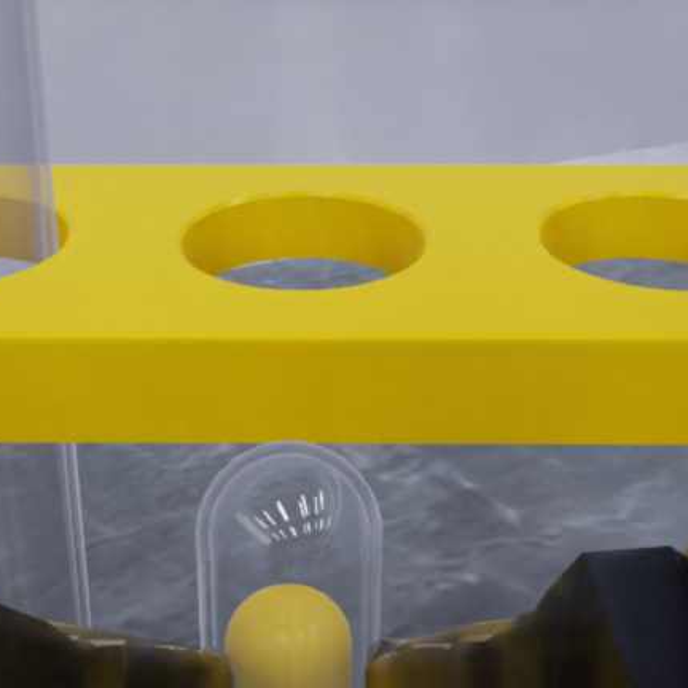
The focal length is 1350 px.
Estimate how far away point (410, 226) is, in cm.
12.5
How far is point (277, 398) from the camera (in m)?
0.105
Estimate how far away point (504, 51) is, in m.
0.393
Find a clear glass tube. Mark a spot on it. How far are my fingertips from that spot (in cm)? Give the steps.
Where the fingertips would meet: at (291, 594), depth: about 9.1 cm
Clear glass tube: at (261, 516), depth: about 7.8 cm
Ahead = object depth - fingertip depth = 7.8 - 9.1 = -1.3 cm
Right of the fingertips: about -0.2 cm
Down from the fingertips: about -0.7 cm
Distance = sqrt(ahead^2 + right^2 + down^2) = sqrt((-1.3)^2 + (-0.2)^2 + (-0.7)^2) = 1.5 cm
